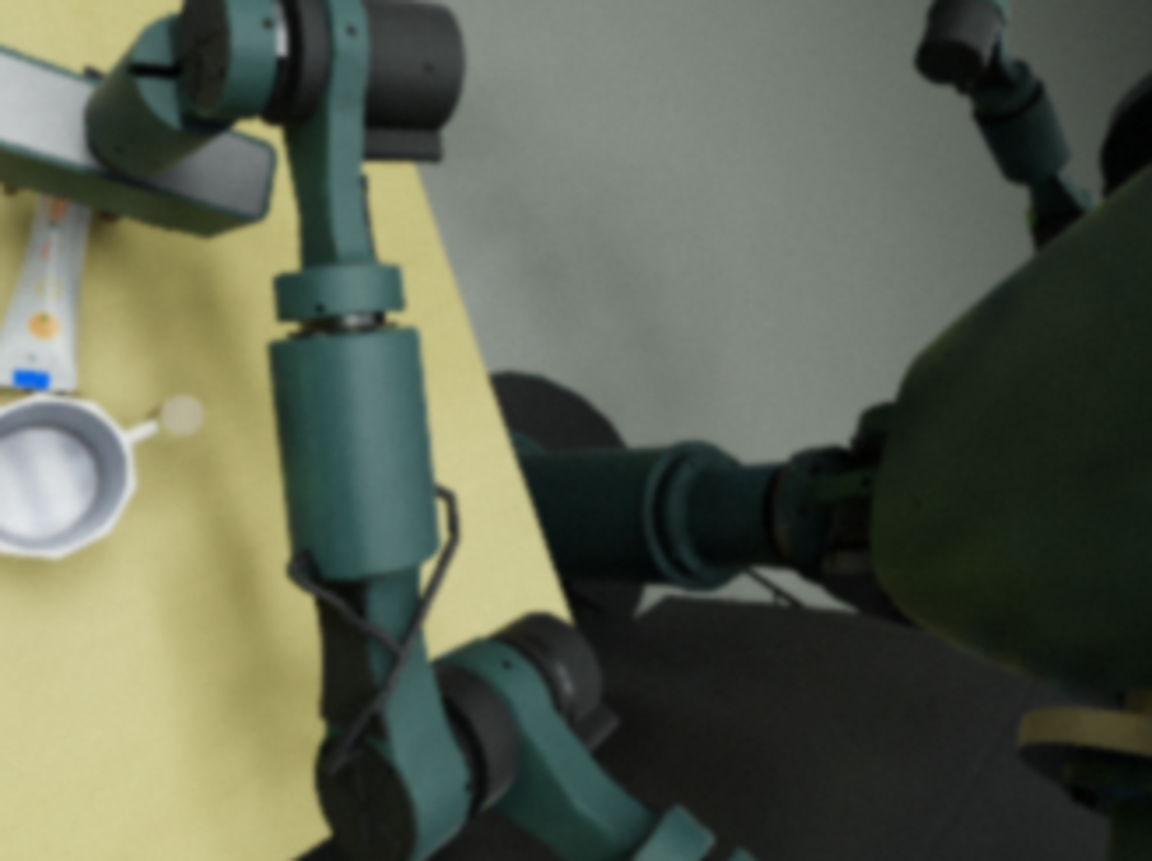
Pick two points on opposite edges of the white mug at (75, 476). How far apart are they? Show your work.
True size ≈ 7.9 cm
Edge pixels: (74, 549), (78, 399)
Size in pixels = √((78 - 74)² + (549 - 399)²) = 150 px
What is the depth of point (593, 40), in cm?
185.9
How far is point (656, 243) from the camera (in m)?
1.859
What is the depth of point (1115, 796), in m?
0.365
